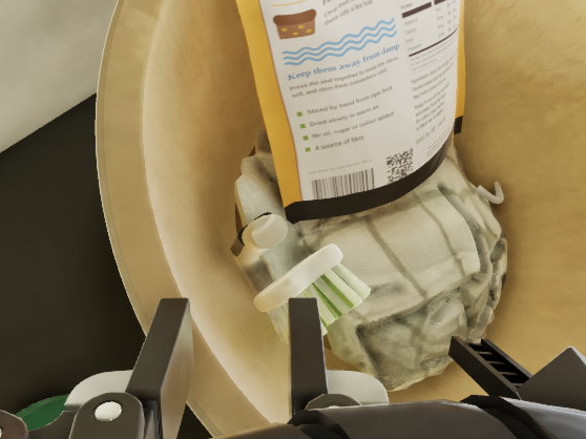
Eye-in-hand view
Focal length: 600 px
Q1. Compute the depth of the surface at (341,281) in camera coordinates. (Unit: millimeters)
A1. About 239 millimeters.

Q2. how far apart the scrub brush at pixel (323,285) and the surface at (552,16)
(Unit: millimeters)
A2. About 211 millimeters.

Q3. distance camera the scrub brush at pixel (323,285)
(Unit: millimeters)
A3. About 242 millimeters.

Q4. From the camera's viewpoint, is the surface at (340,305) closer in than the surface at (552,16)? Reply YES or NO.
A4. YES.

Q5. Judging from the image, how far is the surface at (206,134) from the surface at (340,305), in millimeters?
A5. About 115 millimeters.

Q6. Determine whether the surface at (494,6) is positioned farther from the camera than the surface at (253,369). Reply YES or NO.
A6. YES.

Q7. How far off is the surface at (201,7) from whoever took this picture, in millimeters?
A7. About 251 millimeters.

